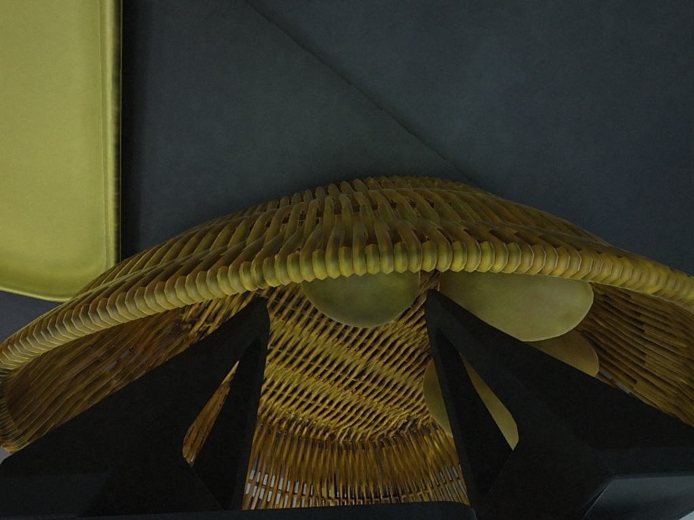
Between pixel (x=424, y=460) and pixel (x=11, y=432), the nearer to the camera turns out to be pixel (x=11, y=432).
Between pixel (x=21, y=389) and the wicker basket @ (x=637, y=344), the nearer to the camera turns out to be pixel (x=21, y=389).
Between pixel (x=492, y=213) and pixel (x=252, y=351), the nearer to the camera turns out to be pixel (x=492, y=213).
